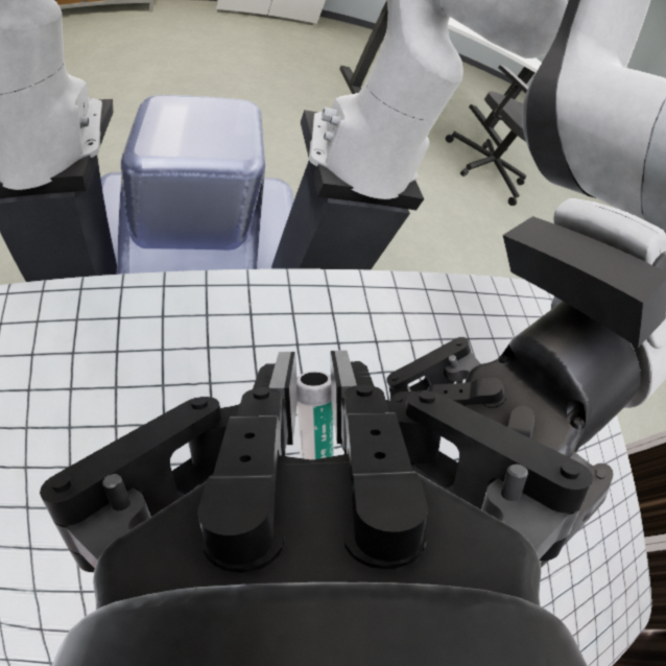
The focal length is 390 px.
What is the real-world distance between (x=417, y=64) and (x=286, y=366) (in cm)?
42.1

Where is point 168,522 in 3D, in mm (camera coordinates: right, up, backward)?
(-32, -36, -64)

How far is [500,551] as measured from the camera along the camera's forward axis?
5.6cm

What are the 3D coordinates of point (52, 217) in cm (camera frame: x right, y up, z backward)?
(-39.2, 16.7, -42.9)

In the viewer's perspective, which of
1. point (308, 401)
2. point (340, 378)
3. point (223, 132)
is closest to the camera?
point (340, 378)

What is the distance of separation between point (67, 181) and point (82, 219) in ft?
0.266

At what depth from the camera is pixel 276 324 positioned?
0.423 meters

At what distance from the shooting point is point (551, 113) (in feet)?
0.606

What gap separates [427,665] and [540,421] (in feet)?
0.607

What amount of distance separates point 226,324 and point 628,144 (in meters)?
0.385

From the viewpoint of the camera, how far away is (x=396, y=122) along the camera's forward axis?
1.468ft

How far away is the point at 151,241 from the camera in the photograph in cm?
56.6

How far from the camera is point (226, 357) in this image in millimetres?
387

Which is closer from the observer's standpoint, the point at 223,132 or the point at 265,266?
the point at 223,132

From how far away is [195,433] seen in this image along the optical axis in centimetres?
9.9

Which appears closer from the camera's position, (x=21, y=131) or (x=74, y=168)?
(x=21, y=131)

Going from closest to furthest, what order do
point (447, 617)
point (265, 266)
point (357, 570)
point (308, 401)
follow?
point (447, 617) → point (357, 570) → point (308, 401) → point (265, 266)

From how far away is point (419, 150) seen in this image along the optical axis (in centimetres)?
51.2

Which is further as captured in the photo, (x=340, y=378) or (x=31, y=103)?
(x=31, y=103)

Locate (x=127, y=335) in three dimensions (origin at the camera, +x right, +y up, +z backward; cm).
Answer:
(-21.1, -0.1, -36.0)

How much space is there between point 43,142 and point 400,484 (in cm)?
52.9

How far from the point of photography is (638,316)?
12.3cm

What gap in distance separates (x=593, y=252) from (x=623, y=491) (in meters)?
0.597
